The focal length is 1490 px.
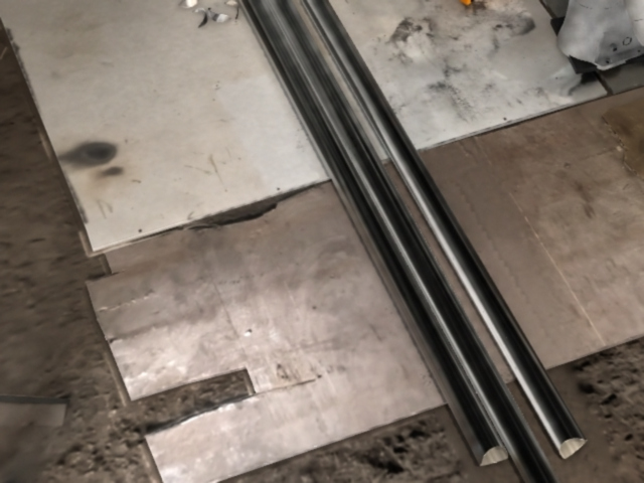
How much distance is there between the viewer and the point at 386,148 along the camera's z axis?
306.9cm

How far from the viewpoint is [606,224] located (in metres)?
2.959

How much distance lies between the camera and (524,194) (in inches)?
118.74

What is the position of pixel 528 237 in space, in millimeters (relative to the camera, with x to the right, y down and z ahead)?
(408, -7, 2942)

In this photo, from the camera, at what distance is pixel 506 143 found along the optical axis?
10.202 feet

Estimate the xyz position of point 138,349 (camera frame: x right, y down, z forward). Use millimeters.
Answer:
(-344, 203, 2793)

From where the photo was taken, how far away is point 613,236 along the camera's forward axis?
293.8cm

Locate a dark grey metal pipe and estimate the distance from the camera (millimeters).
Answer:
[430, 345], 2720 millimeters

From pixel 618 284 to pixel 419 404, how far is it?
0.476m

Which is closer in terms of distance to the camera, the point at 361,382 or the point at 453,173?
the point at 361,382

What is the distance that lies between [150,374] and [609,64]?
4.012ft

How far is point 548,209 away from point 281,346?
62.4 cm

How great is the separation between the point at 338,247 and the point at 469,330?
34.9cm

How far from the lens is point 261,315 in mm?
2837

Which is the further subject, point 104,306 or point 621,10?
point 621,10

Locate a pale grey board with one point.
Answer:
[636,78]

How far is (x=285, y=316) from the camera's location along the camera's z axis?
283.4 centimetres

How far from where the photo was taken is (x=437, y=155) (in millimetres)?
3093

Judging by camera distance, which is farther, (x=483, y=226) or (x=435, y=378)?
(x=483, y=226)
